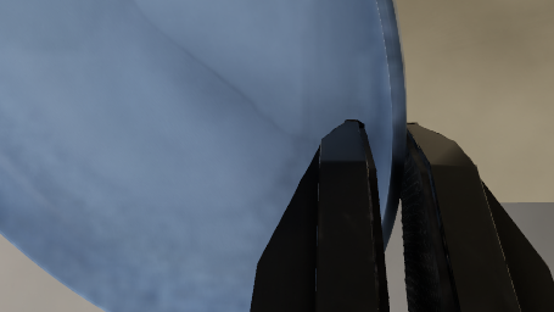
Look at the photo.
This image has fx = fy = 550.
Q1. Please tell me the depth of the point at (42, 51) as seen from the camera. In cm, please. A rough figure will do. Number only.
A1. 17

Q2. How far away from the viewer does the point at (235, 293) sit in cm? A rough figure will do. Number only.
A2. 17

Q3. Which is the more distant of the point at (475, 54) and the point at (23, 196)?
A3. point at (475, 54)

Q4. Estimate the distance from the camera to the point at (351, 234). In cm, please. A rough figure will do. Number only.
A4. 6

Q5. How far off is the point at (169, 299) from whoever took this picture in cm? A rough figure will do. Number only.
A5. 18

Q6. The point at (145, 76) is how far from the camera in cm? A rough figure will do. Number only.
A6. 15

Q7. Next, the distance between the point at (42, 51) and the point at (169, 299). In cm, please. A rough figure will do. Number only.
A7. 9

